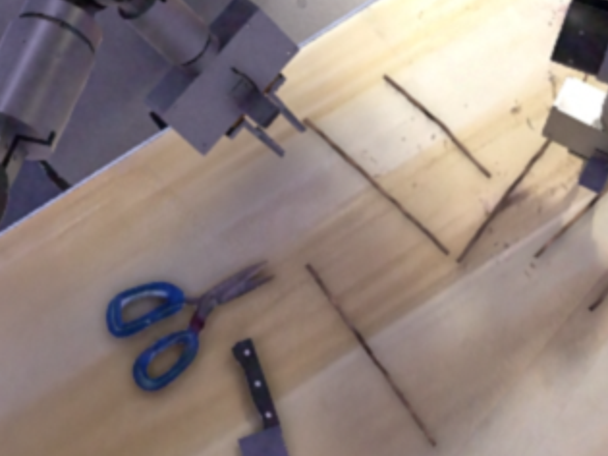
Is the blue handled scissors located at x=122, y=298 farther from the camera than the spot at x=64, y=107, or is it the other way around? blue handled scissors located at x=122, y=298
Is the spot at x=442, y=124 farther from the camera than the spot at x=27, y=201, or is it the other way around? spot at x=27, y=201
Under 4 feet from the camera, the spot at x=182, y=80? no
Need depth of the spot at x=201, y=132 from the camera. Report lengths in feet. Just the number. 6.7
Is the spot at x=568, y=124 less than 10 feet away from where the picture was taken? yes
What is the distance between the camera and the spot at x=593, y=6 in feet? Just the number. 6.7
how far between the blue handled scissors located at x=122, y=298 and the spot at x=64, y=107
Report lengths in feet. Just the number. 1.3
